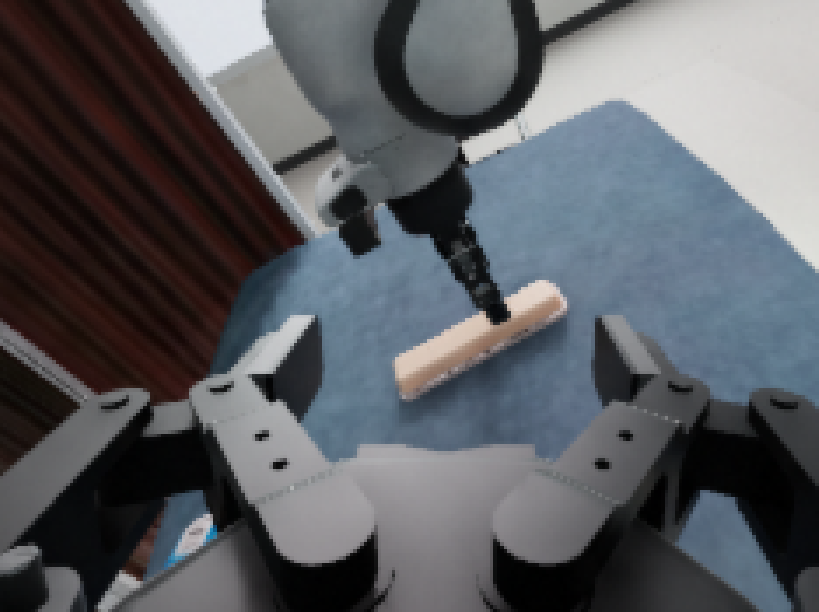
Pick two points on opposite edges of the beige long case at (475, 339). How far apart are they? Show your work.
True size ≈ 19.4 cm
Edges: (396, 383), (559, 294)
Apparent size = √((559 - 396)² + (383 - 294)²) = 186 px
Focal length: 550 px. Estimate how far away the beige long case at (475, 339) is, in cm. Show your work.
Distance from the camera = focal length · true size / apparent size = 550 · 19.4 / 186 = 57.4 cm
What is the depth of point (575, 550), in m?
0.063
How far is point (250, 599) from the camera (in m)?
0.067
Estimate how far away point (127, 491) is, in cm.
10.7
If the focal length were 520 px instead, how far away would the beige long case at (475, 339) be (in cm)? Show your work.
Distance from the camera = focal length · true size / apparent size = 520 · 19.4 / 186 = 54.2 cm
